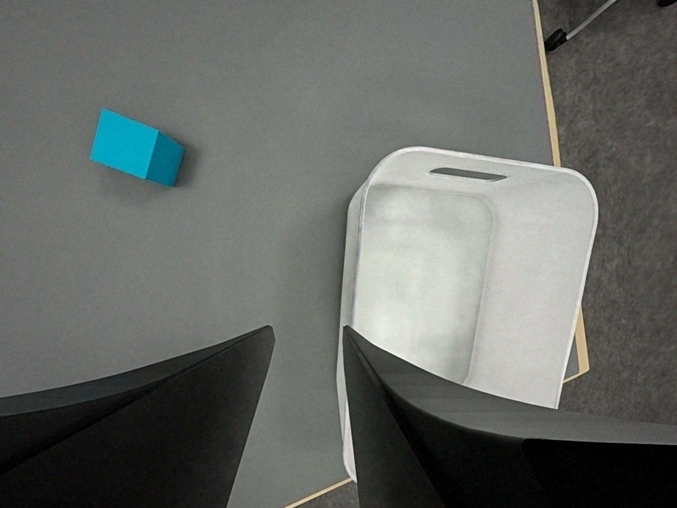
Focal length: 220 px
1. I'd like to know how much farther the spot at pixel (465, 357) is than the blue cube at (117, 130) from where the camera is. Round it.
5 inches behind.
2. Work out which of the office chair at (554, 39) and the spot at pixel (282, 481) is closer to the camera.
That would be the spot at pixel (282, 481).
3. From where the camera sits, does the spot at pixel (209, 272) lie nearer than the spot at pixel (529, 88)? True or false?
True.
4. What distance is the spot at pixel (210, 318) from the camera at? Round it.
Around 9 inches.
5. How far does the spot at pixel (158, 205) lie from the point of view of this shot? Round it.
The camera is 8 inches from the spot at pixel (158, 205).
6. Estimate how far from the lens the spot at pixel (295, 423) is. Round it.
It's roughly 10 inches from the lens.
